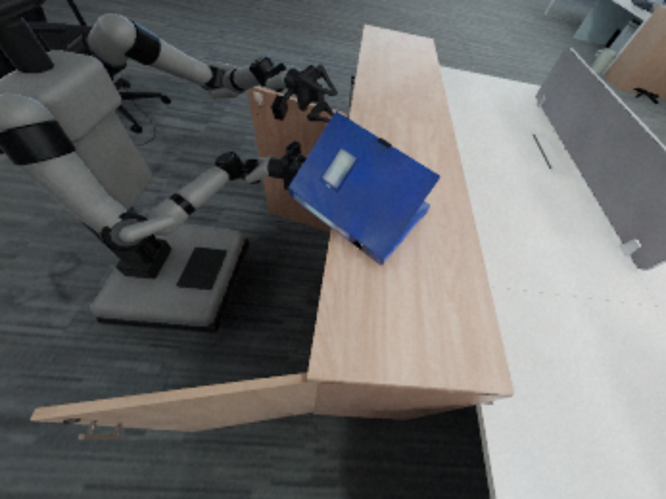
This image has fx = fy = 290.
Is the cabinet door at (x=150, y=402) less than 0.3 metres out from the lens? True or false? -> false
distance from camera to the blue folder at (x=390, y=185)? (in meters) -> approx. 0.65 metres
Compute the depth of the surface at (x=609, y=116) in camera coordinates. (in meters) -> approx. 0.96 metres
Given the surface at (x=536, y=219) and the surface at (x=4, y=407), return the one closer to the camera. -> the surface at (x=536, y=219)
